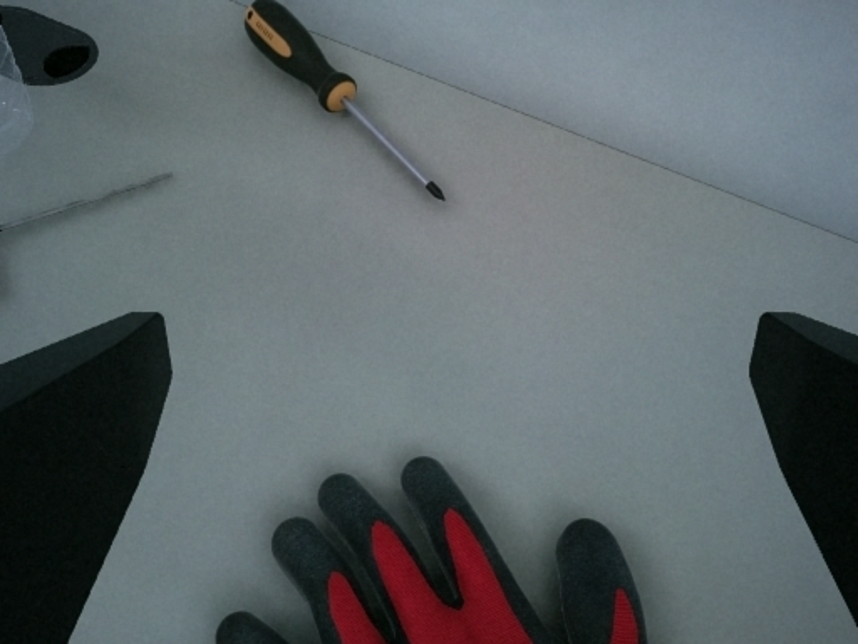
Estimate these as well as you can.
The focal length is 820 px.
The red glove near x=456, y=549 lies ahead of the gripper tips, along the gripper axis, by 154 millimeters.
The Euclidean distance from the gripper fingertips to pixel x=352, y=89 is 427 millimeters.
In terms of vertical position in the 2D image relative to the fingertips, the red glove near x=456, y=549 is further down.
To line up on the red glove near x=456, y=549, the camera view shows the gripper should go down.
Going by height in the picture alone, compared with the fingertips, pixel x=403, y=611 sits lower.
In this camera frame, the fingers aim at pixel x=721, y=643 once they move down.
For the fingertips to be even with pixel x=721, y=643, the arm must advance 153 millimeters.
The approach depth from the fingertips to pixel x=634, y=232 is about 359 millimeters.
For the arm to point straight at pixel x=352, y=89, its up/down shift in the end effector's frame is 40 millimeters down.
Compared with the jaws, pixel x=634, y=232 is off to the right.
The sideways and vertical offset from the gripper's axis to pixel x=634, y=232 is 118 millimeters right and 111 millimeters down.
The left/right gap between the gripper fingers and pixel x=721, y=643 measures 121 millimeters right.
